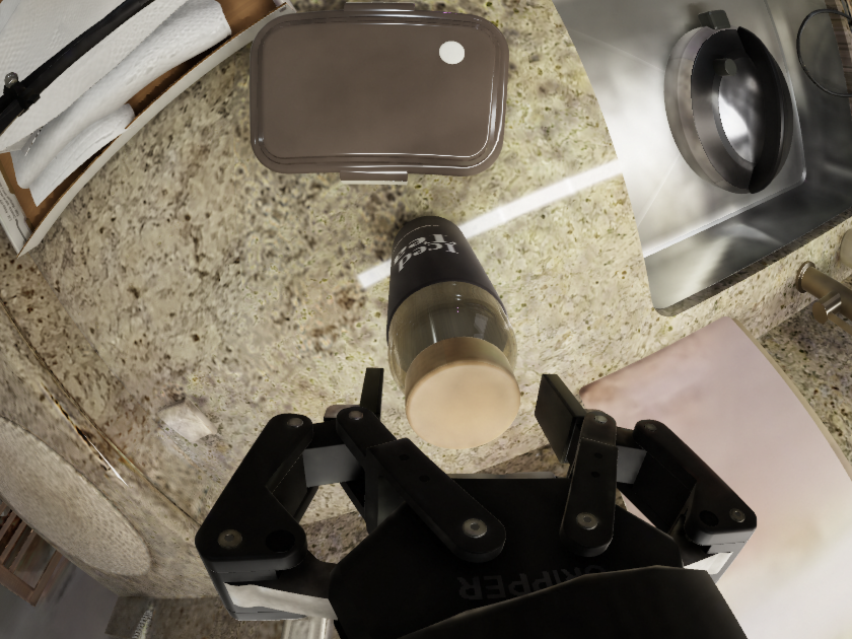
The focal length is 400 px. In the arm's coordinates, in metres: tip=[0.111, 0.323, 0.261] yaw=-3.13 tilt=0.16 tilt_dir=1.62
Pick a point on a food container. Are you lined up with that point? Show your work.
Food container: pixel (449, 116)
Going straight down, the gripper lands at: (429, 248)
Gap right in the image ≈ 0.000 m
Gap up in the image ≈ 0.117 m
Image right, in the arm's axes = (cos(yaw), sin(yaw)) = (cos(-3.13), sin(-3.13)) = (-1.000, -0.012)
Image up, in the arm's axes = (-sin(yaw), cos(yaw)) = (0.012, -1.000)
Move = gap right × image right + gap up × image up = 0.000 × (-1.000, -0.012) + 0.117 × (0.012, -1.000) = (0.001, -0.117) m
New position = tip + move = (0.111, 0.323) + (0.001, -0.117) = (0.112, 0.206) m
Length of the move = √(0.001² + (-0.117)²) = 0.117 m
Lined up (within 0.02 m)? 0.117 ≥ 0.02, so no
